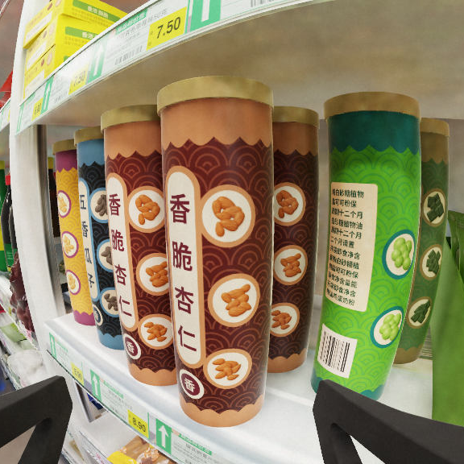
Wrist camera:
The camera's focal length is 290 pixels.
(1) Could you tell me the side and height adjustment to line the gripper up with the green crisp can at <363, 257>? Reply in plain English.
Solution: Adjust 4.0 in to the right and 0.9 in up.
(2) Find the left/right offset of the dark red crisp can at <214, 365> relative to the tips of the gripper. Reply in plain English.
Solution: 0.4 in to the right, approximately.
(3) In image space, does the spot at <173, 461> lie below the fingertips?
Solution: Yes.
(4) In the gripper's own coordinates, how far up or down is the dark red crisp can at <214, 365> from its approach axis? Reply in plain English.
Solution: The up/down move of the end effector in its own frame that lines it up with the dark red crisp can at <214, 365> is 1.7 in down.
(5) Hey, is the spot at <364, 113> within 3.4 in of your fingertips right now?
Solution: no
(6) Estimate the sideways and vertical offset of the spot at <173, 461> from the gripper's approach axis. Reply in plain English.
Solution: In gripper coordinates, pointing the fingers straight at the spot at <173, 461> calls for a shift of 1.4 in to the left and 10.9 in down.
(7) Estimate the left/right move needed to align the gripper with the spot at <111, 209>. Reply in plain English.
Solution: From here, 2.5 in to the left.
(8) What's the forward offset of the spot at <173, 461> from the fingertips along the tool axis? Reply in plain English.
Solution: 6.3 in along the approach axis.
